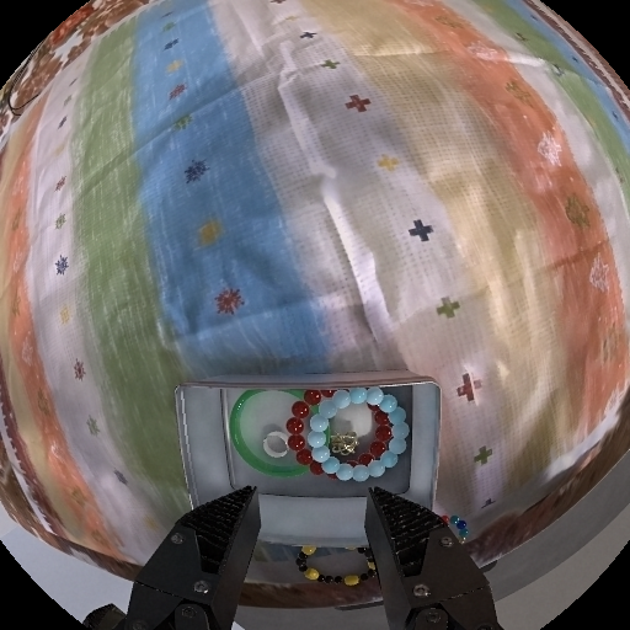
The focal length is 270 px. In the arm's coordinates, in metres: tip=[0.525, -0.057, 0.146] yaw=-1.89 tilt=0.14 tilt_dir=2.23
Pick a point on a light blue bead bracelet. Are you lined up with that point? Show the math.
Light blue bead bracelet: pixel (331, 468)
Going straight down, the gripper lands at: (318, 453)
Error right in the image ≈ 0.009 m
Error up in the image ≈ -0.010 m
Image right, in the arm's axes = (cos(yaw), sin(yaw)) = (cos(-1.89), sin(-1.89)) = (-0.314, -0.949)
Image up, in the arm's axes = (-sin(yaw), cos(yaw)) = (0.949, -0.314)
Move = error right * image right + error up * image up = 0.009 * (-0.314, -0.949) + (-0.010) * (0.949, -0.314) = (-0.012, -0.005) m
Goal = tip + move = (0.525, -0.057) + (-0.012, -0.005) = (0.513, -0.062) m
Distance to move = sqrt((-0.012)^2 + (-0.005)^2) = 0.013 m
Lined up (within 0.02 m)? 0.013 < 0.02, so yes
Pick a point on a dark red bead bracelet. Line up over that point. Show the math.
Dark red bead bracelet: pixel (292, 425)
Going straight down, the gripper lands at: (318, 453)
Error right in the image ≈ -0.018 m
Error up in the image ≈ 0.017 m
Image right, in the arm's axes = (cos(yaw), sin(yaw)) = (cos(-1.89), sin(-1.89)) = (-0.314, -0.949)
Image up, in the arm's axes = (-sin(yaw), cos(yaw)) = (0.949, -0.314)
Move = error right * image right + error up * image up = -0.018 * (-0.314, -0.949) + 0.017 * (0.949, -0.314) = (0.022, 0.012) m
Goal = tip + move = (0.525, -0.057) + (0.022, 0.012) = (0.547, -0.045) m
Distance to move = sqrt(0.022^2 + 0.012^2) = 0.025 m
Lined up already (within 0.02 m)? 0.025 >= 0.02, so no
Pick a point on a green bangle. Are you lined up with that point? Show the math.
Green bangle: pixel (235, 437)
Going straight down, the gripper lands at: (318, 453)
Error right in the image ≈ -0.065 m
Error up in the image ≈ -0.002 m
Image right, in the arm's axes = (cos(yaw), sin(yaw)) = (cos(-1.89), sin(-1.89)) = (-0.314, -0.949)
Image up, in the arm's axes = (-sin(yaw), cos(yaw)) = (0.949, -0.314)
Move = error right * image right + error up * image up = -0.065 * (-0.314, -0.949) + (-0.002) * (0.949, -0.314) = (0.019, 0.062) m
Goal = tip + move = (0.525, -0.057) + (0.019, 0.062) = (0.544, 0.005) m
Distance to move = sqrt(0.019^2 + 0.062^2) = 0.065 m
Lined up (within 0.02 m)? 0.065 >= 0.02, so no
